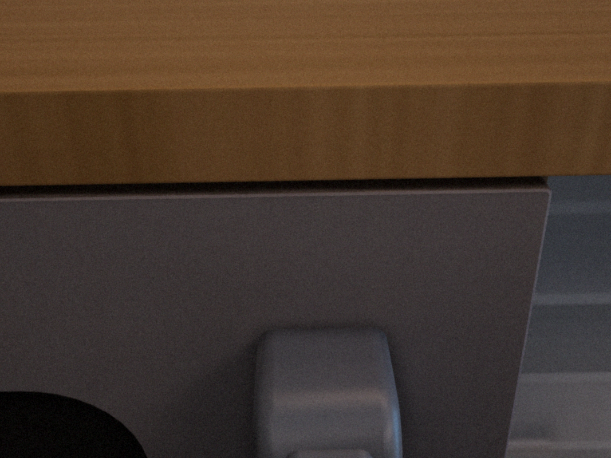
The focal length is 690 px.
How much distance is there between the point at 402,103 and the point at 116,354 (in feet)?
0.17

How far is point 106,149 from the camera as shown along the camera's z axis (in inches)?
3.13

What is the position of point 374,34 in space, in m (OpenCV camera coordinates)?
(0.009, -0.027, 0.095)

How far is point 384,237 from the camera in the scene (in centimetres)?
8.8

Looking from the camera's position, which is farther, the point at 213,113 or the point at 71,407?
the point at 71,407

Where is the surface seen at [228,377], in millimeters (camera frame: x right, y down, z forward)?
(-11, 21, 99)

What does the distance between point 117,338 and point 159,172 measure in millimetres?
28

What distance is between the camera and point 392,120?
78 mm

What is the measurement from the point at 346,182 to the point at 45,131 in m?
0.04

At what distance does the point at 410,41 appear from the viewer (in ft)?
0.30

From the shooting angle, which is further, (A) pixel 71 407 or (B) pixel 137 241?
(A) pixel 71 407

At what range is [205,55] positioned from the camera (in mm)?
87

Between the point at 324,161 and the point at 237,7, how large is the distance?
0.137 feet

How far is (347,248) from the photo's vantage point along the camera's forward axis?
0.09 meters

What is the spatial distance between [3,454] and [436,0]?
4.11 inches

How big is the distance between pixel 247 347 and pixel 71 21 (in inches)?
2.17

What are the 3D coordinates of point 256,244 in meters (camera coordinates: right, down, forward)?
(-0.006, 0.002, 0.088)

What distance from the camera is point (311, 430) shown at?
0.268ft

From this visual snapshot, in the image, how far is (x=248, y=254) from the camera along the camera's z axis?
0.291ft

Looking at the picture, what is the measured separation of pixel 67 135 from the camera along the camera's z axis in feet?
0.26

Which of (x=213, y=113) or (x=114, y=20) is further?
(x=114, y=20)
